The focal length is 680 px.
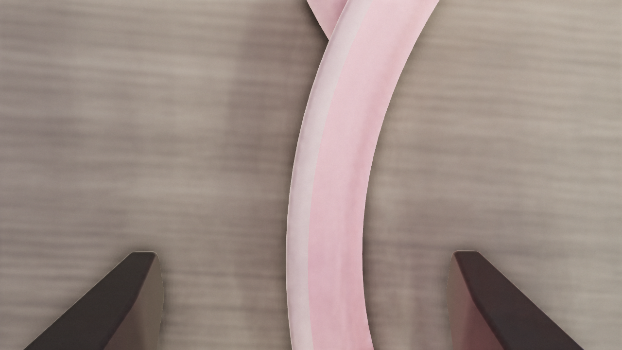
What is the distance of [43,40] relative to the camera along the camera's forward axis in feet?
0.419

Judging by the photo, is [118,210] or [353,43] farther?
[118,210]

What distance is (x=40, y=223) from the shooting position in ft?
0.423

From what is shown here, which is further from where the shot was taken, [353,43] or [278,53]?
[278,53]

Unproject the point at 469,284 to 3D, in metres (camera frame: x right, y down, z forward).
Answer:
(0.023, 0.016, 0.100)

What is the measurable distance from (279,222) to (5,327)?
56 mm

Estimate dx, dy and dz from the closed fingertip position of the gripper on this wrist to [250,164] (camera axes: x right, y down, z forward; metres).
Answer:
(-0.011, -0.019, 0.018)

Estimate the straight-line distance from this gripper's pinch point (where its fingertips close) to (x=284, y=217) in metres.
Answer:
0.022

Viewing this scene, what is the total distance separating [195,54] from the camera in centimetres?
13.0

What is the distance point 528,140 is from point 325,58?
0.054m

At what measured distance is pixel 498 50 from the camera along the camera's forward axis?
136mm

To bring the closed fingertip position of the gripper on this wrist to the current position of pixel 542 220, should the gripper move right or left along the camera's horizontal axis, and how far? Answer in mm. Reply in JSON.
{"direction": "right", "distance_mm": 48}

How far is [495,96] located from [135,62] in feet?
0.233

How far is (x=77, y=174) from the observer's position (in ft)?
0.424

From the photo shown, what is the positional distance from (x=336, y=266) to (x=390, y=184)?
1.35 inches

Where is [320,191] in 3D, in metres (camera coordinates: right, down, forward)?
(0.001, 0.002, 0.104)

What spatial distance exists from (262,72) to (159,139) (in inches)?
0.93

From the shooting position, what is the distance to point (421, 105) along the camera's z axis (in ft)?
0.442

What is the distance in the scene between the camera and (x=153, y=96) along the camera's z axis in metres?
0.130

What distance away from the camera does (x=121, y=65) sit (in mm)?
129

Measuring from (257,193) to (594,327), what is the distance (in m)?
0.074

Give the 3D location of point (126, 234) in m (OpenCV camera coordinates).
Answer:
(-0.035, 0.011, 0.130)

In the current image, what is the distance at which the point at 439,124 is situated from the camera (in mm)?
135

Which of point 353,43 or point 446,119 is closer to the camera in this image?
point 353,43
